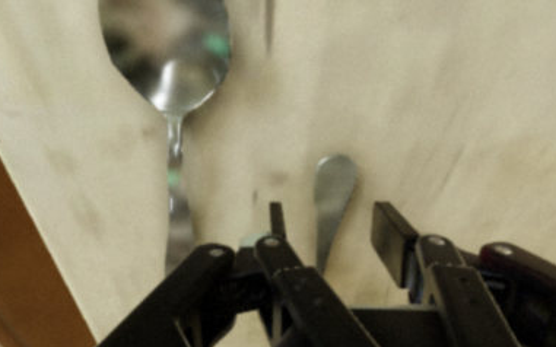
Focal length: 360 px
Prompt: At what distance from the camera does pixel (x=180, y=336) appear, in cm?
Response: ~7.9cm

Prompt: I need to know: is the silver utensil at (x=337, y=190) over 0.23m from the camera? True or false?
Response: false

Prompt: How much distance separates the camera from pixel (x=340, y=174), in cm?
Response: ~17.0cm

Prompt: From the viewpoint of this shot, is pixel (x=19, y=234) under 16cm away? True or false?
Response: false

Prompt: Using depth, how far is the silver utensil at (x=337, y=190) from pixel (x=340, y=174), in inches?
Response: ~0.4in

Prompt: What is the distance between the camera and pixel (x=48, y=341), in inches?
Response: ~15.9in

